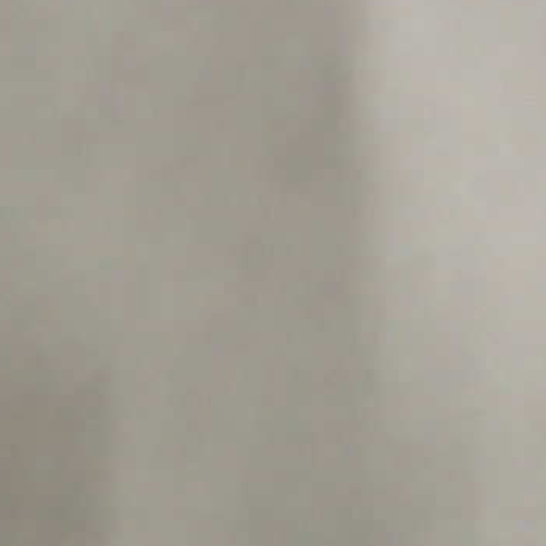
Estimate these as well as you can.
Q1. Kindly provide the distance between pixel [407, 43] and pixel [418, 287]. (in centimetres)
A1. 2.8 centimetres.

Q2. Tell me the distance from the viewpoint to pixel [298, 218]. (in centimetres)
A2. 13.6 centimetres.

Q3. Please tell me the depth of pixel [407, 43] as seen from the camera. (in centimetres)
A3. 14.1 centimetres.

